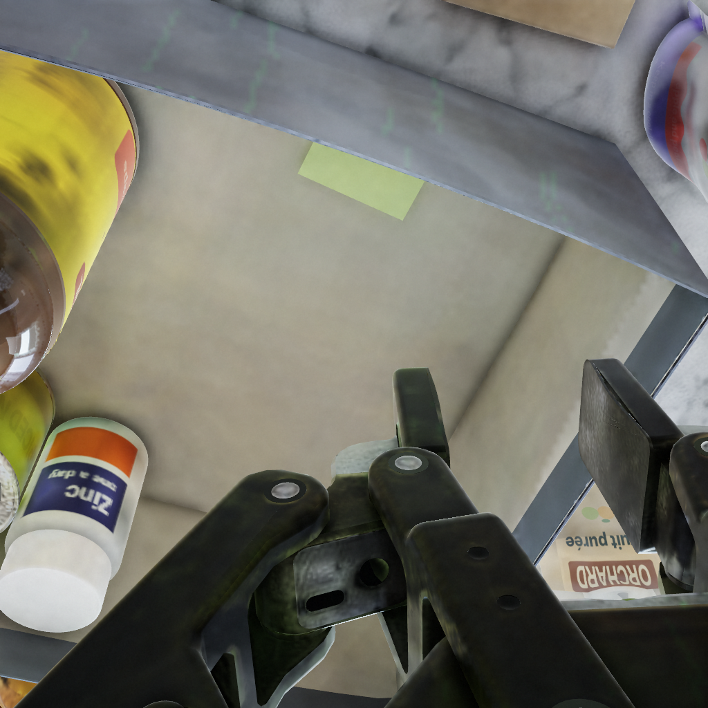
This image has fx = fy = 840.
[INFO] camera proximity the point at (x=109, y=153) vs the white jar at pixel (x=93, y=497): the point at (x=109, y=153)
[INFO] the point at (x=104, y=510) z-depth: 38.5 cm
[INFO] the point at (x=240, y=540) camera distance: 10.8 cm
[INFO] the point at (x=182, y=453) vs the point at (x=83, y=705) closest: the point at (x=83, y=705)
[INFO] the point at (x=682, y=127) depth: 31.4 cm
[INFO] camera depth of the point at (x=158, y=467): 45.1 cm
